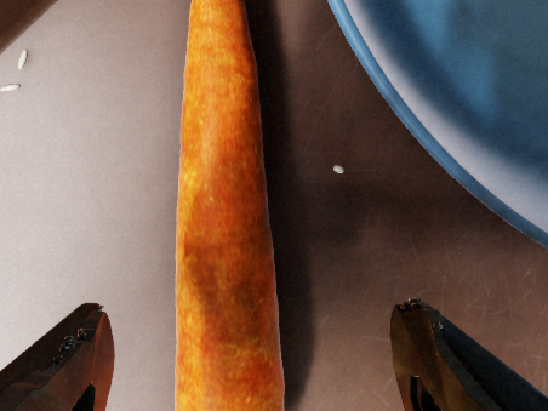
> Is the gripper more to the left than the point at (462, 100) is? (Y/N)
Y
> What vertical jog, in the tool frame, puts the fingertips in line with the orange carrot seen at (222, 101)? Answer in a sentence.
In the gripper frame, the vertical correction needed to align with the orange carrot seen at (222, 101) is 3 cm up.
> Find the distance between the orange carrot seen at (222, 101) and the camera. Answer in a sentence.
The range from the camera to the orange carrot seen at (222, 101) is 12 cm.
> How do I reposition the tool tip sideways and up or down so it's aimed at the point at (227, 358)? Answer in a sentence.
The sideways and vertical offset from the gripper's axis to the point at (227, 358) is 1 cm left and 2 cm down.
> Distance from the jaw tips to the point at (462, 100) along the approach axis? Answer in a sentence.
The along-axis distance from the fingertips to the point at (462, 100) works out to 5 cm.
> What up/down adjustment of the end effector, in its own frame, centers it on the point at (462, 100)? Answer in a sentence.
In the wrist view, the vertical jog that puts the tool tip in line with the point at (462, 100) is 2 cm up.
